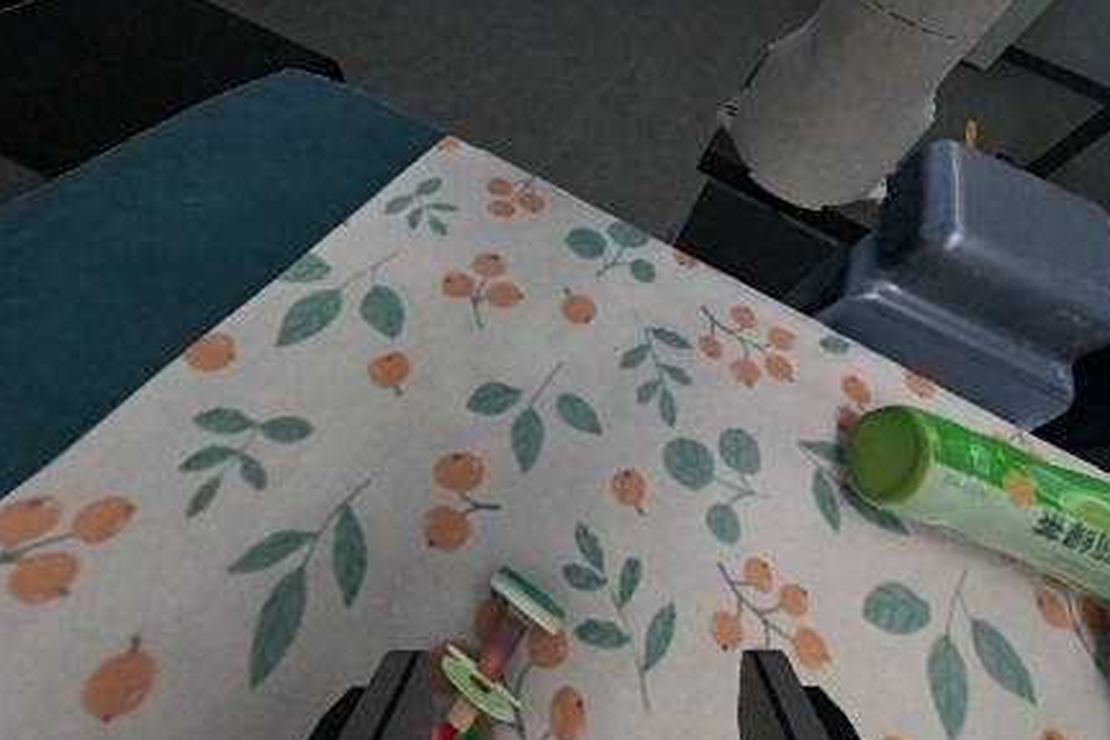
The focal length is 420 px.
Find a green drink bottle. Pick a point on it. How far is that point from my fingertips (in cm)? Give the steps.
Where the fingertips would meet: at (585, 692), depth ≈ 8.1 cm
Green drink bottle: at (1103, 558), depth ≈ 23.2 cm
Ahead = object depth - fingertip depth = 23.2 - 8.1 = 15.1 cm
Right of the fingertips ≈ 28.6 cm
Down from the fingertips ≈ 5.2 cm
Straight-line distance = √(ahead² + right² + down²) = √(15.1² + 28.6² + 5.2²) = 32.8 cm
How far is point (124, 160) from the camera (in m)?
0.294
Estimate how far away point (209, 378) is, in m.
0.237
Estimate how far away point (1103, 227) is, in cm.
45.0
